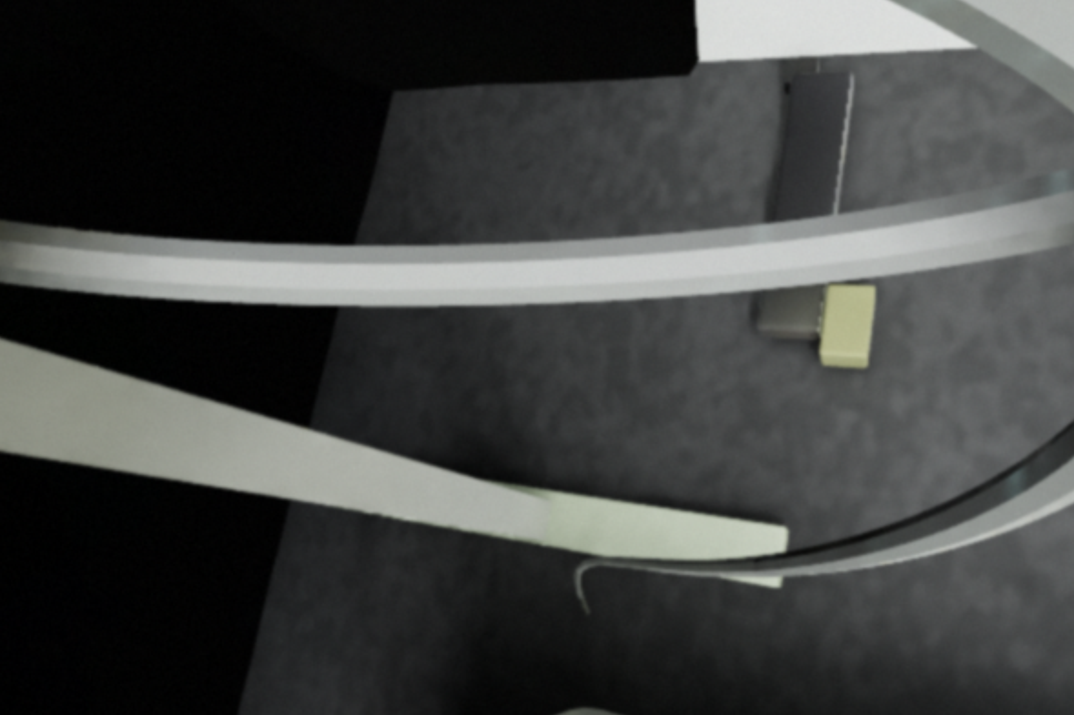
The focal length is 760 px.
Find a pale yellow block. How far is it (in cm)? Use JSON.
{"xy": [854, 341], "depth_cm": 84.7}
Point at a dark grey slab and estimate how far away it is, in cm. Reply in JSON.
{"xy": [809, 175], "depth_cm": 92.0}
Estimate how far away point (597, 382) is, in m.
1.00
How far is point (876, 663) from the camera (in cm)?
82.1
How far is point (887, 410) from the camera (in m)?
0.87
